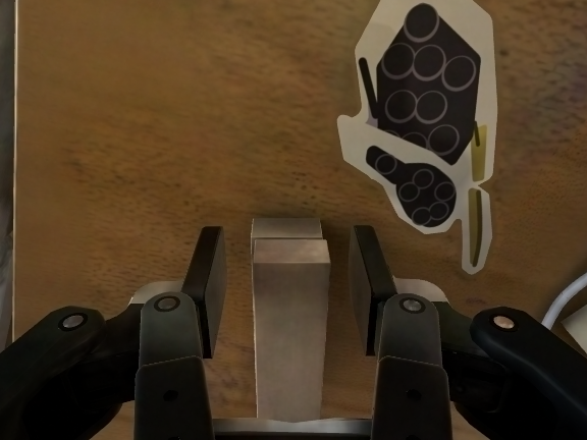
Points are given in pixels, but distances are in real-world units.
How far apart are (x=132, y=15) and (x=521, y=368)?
13.5 cm

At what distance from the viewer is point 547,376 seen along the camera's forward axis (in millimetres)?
83

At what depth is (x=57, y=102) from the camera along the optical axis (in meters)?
0.14

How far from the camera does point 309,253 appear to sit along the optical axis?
0.14m

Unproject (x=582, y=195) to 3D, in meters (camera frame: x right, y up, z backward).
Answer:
(0.104, 0.009, -0.162)

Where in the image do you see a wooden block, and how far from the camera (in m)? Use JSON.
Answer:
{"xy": [283, 229], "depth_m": 0.154}

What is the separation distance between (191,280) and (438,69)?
99 millimetres

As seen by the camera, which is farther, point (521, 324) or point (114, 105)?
point (114, 105)

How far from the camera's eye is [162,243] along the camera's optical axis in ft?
0.55

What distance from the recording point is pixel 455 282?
0.584 ft

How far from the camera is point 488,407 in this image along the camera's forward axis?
0.325ft

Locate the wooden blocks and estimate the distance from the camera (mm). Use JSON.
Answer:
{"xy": [294, 283], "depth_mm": 140}

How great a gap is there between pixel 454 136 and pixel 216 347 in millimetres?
127

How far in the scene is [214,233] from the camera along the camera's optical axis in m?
0.13

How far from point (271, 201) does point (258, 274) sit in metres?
0.03

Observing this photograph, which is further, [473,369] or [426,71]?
[426,71]

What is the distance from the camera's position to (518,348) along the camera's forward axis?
0.09 m

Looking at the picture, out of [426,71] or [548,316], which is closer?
[426,71]

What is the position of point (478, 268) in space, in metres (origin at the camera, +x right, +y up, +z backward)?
(0.072, -0.019, -0.175)
